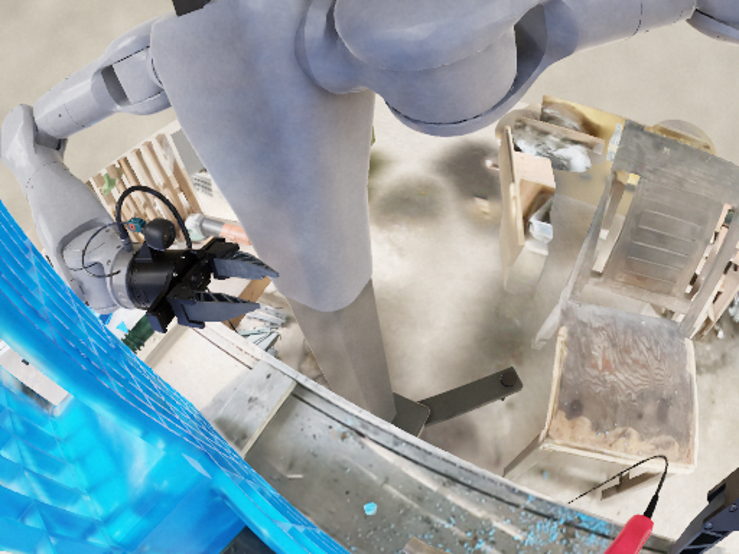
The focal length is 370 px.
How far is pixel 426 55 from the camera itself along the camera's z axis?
6.77 inches

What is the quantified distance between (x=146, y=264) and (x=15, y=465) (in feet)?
0.798

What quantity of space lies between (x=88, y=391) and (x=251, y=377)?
365mm

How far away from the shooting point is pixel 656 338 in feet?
2.656

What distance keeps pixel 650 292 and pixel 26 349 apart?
1183mm

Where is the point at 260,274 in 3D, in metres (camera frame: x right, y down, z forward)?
(-0.114, -0.002, 0.375)

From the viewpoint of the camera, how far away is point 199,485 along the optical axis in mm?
260

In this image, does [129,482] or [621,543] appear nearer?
[129,482]

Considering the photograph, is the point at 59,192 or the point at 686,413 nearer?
the point at 59,192

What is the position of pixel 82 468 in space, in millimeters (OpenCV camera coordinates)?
(-278, 186, 248)

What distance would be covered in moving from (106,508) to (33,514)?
8.9cm

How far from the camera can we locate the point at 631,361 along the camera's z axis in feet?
2.570

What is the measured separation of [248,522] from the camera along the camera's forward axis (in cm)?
24.4

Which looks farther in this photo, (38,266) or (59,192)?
(59,192)

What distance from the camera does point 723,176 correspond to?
23.81 inches

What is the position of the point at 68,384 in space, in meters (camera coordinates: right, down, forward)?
(-0.178, 0.063, 0.161)

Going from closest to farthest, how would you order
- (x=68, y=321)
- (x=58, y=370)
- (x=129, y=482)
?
(x=58, y=370) → (x=68, y=321) → (x=129, y=482)

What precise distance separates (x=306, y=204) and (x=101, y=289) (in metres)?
0.281

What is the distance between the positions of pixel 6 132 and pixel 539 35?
71.4cm

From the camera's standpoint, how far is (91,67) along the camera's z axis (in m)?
0.344

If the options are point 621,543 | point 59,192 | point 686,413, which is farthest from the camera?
point 686,413

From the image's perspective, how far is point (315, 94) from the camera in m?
0.266

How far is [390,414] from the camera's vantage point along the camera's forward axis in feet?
3.295
